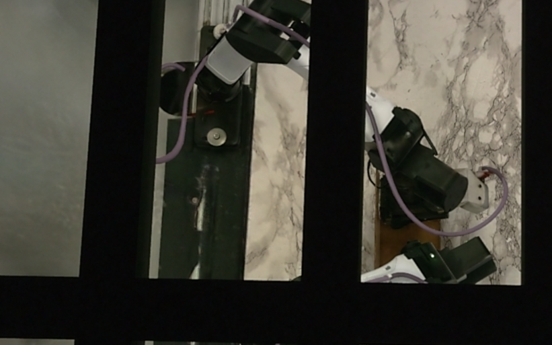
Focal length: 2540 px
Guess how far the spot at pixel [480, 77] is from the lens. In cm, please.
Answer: 395
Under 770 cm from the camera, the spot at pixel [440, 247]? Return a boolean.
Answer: true
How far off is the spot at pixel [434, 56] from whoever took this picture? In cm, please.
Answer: 396
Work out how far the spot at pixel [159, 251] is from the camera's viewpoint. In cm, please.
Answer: 387
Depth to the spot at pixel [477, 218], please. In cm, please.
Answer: 386
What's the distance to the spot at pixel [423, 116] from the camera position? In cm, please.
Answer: 393
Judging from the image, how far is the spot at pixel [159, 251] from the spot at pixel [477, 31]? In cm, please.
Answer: 61
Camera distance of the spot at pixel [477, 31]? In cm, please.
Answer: 398
